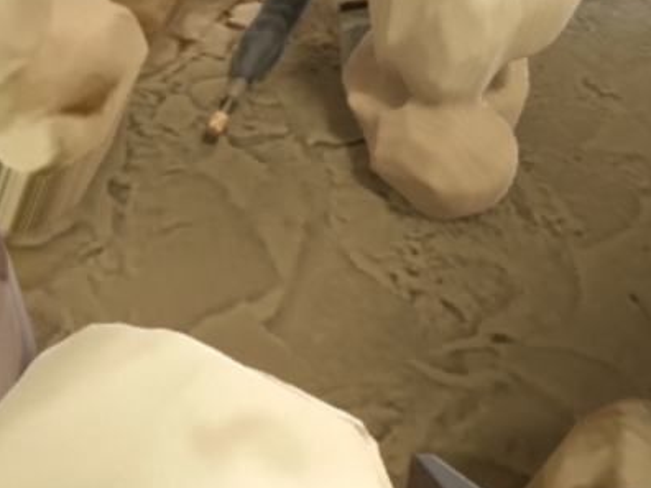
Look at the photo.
| Euclidean the spot at pixel [214, 401]–the pale figurine at [426, 87] (millimeters) | 255 |
| the pale figurine at [426, 87] depth (from camera) (millimeters) | 313 |
| farther from viewpoint the spot at pixel [263, 71] vs the spot at pixel [326, 429] | spot at pixel [263, 71] |
| distance from the spot at pixel [464, 4] to the spot at pixel [416, 36] (millimeters) | 25 |
| the spot at pixel [214, 401] depth from viewpoint (millimeters) | 74 |
| distance camera to the spot at pixel [489, 22] (millimeters) | 285 |
| 3D distance between the spot at pixel [263, 71] and the spot at pixel [461, 22] (millimeters) | 119 |
